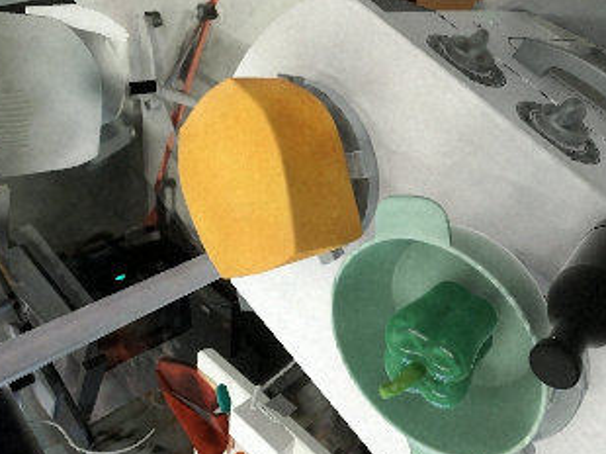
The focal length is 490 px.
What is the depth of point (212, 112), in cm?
31.0
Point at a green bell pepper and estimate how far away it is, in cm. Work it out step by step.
Position in the image: (427, 345)
Opposite edges: (428, 400), (449, 279)
Size in pixels = sqrt((449 - 428)**2 + (400 - 279)**2) = 123 px
Actual size ~ 5.9 cm
Depth = focal length * actual size / size in pixels = 490 * 5.9 / 123 = 23.5 cm
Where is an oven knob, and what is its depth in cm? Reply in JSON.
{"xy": [558, 120], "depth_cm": 28.4}
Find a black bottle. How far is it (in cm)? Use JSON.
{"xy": [591, 280], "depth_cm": 19.0}
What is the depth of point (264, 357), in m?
1.376
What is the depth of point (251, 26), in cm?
170.4
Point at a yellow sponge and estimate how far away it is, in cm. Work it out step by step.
Position in the image: (292, 182)
Opposite edges: (234, 78), (292, 264)
Size in pixels = sqrt((292 - 234)**2 + (264 - 78)**2) = 195 px
Actual size ~ 11.4 cm
Depth = focal length * actual size / size in pixels = 490 * 11.4 / 195 = 28.6 cm
